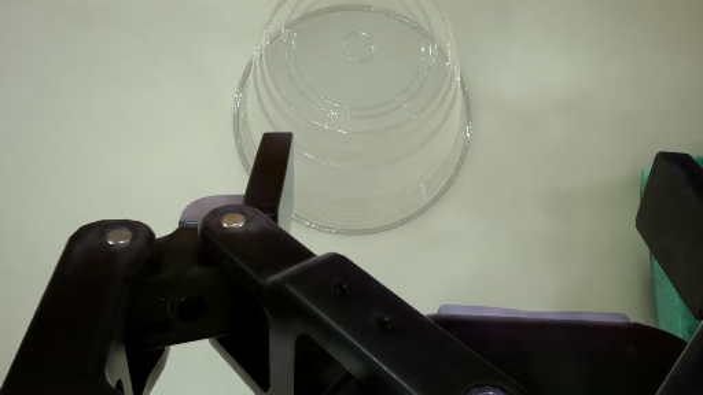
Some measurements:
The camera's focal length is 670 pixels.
Operator: How far ahead of the fingertips, along the approach axis, is the point at 453,236? Reply in plain English.
Robot: Along the tool axis, the point at 453,236 sits beyond the tool tip by 6.0 cm.
Operator: Is the point at 683,111 left or right of the robot hand? Reply in plain English.
Robot: Compared with the jaws, the point at 683,111 is off to the right.
Operator: At what distance from the camera does the point at 683,111 appear? Reply in plain English.
Robot: The estimated depth of the point at 683,111 from the camera is 27.0 cm.
